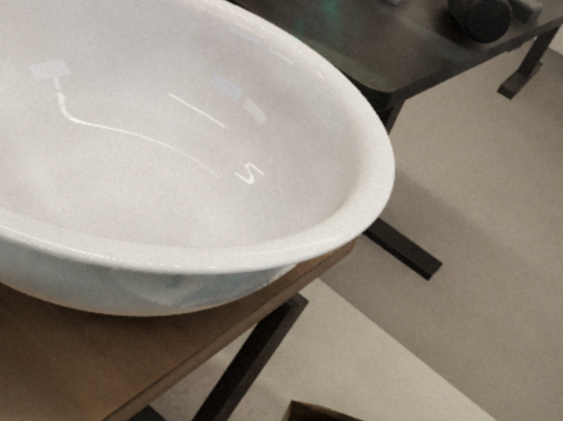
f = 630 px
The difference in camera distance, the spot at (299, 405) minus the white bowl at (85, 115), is 53.9 centimetres.
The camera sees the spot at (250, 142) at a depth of 33.6 centimetres.
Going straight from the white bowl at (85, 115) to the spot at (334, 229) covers 17.1 centimetres.
